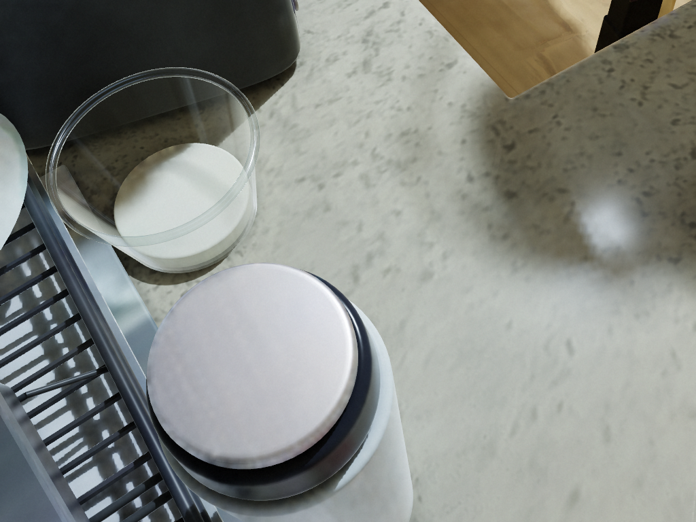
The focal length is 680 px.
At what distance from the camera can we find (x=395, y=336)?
0.414m

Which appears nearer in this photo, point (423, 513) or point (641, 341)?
point (423, 513)

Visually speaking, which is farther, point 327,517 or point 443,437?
point 443,437

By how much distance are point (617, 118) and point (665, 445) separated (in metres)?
0.226

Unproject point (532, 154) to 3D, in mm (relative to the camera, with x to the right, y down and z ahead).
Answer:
(127, -73, 466)

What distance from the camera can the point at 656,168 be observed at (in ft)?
1.474

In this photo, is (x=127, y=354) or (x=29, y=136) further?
(x=29, y=136)

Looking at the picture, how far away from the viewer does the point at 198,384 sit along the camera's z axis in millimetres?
176

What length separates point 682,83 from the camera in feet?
1.575

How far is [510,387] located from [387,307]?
0.089 m

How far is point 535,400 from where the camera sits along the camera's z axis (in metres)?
0.386

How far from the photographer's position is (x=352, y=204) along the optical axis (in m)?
0.464

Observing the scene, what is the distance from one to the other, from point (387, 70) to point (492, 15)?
1.341 m

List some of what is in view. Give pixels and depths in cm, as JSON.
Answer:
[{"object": "dish rack", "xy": [63, 255], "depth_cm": 35.3}, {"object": "clear plastic container", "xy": [175, 141], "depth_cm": 48.6}]

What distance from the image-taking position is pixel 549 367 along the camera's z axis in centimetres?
39.4

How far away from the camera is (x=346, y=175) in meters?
0.476

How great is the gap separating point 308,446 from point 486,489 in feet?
0.749

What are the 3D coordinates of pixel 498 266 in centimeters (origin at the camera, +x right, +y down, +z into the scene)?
(9.5, 0.4, 42.9)
